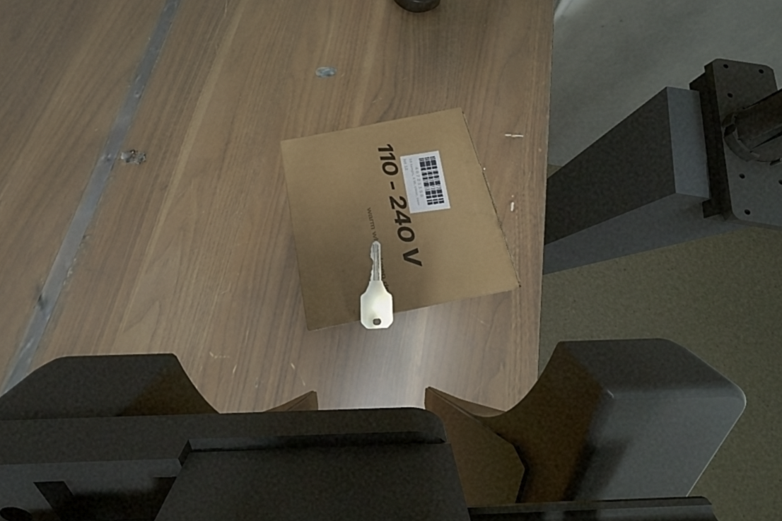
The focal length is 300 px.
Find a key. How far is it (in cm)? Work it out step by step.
Location: (369, 302)
Endpoints: (376, 241), (376, 328)
Apparent size = 328 - 241 = 87 px
Actual size ≈ 6.1 cm
Distance = focal length * actual size / apparent size = 300 * 6.1 / 87 = 21.0 cm
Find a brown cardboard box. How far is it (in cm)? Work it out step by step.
Location: (423, 176)
Endpoints: (293, 236), (492, 195)
Apparent size = sqrt((492 - 293)^2 + (236 - 195)^2) = 203 px
Actual size ≈ 15.2 cm
Distance = focal length * actual size / apparent size = 300 * 15.2 / 203 = 22.5 cm
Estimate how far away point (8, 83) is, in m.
0.35
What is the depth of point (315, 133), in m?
0.34
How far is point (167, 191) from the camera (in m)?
0.32
